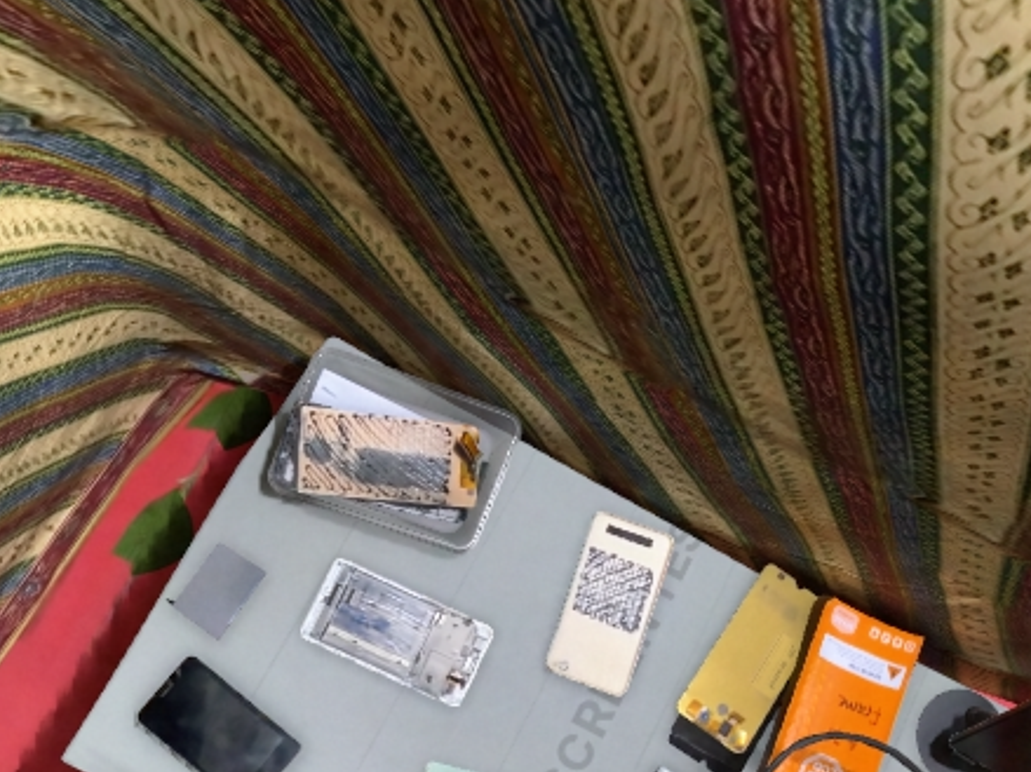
need width of the gold phone back cover
a. 0.070 metres
b. 0.007 metres
c. 0.016 metres
d. 0.033 metres
a
longest dimension the gold phone back cover
a. 0.033 metres
b. 0.016 metres
c. 0.067 metres
d. 0.137 metres
d
Work out how far the black phone at x=210, y=726 is from the camera's viewpoint.
a. 1.149 metres
b. 0.564 metres
c. 0.805 metres
c
